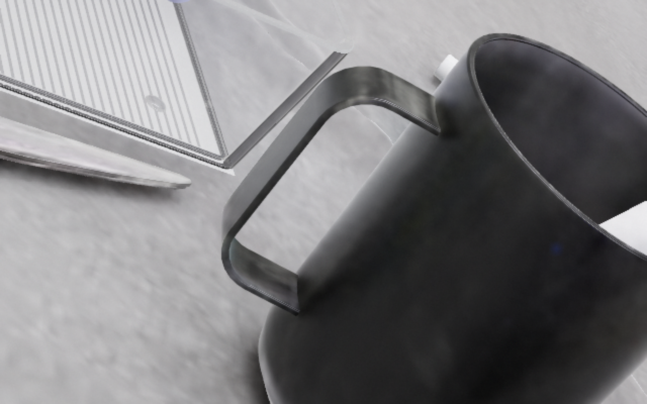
Estimate the distance that separates the surface at (613, 44) and the surface at (301, 288). Report lengths in cm.
Answer: 40.3
Is the surface at (613, 44) nearer than 200 centimetres to the camera or not? Answer yes or no.
Answer: Yes.
Let me know how far beyond the surface at (514, 149) the surface at (177, 222) sits along the viewing direction. Report lengths in cm.
Answer: 10.2
